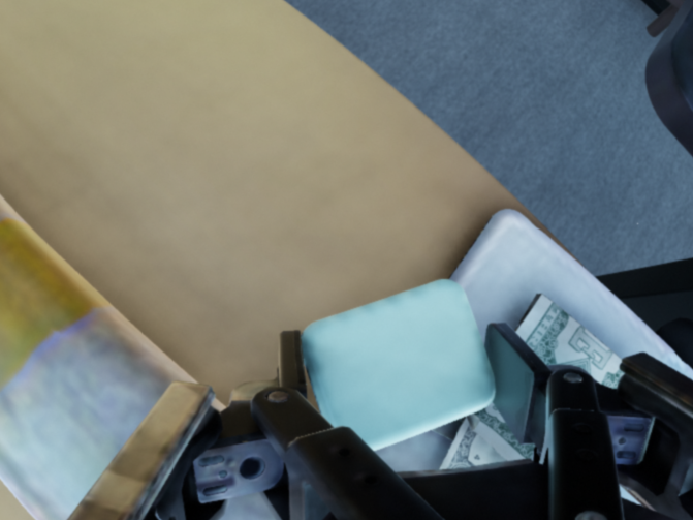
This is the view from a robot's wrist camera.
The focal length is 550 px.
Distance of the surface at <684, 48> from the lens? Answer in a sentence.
The camera depth at the surface at <684, 48> is 7.0 inches.
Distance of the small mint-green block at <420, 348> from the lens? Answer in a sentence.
The camera depth at the small mint-green block at <420, 348> is 6.2 inches.
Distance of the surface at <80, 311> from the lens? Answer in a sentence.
The camera depth at the surface at <80, 311> is 5.9 inches.
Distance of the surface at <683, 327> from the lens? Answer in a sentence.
The camera depth at the surface at <683, 327> is 9.4 inches.
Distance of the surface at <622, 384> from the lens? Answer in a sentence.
The camera depth at the surface at <622, 384> is 4.7 inches.
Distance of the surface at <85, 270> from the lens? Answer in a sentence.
The camera depth at the surface at <85, 270> is 8.6 inches.
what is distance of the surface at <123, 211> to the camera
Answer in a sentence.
The surface at <123, 211> has a depth from the camera of 8.8 inches.
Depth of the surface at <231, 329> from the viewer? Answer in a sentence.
The camera's distance to the surface at <231, 329> comes out to 8.8 inches.
